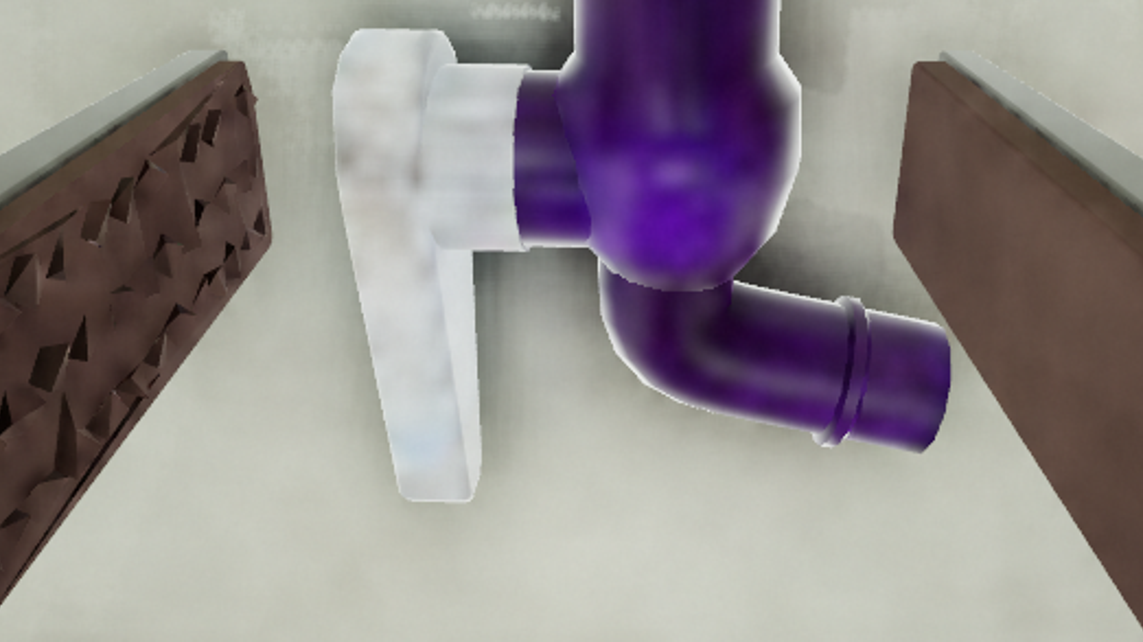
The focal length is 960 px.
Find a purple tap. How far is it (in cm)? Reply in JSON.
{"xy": [504, 150], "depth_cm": 10.1}
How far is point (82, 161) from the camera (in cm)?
6.6
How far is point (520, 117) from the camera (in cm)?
10.2
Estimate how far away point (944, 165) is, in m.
0.085
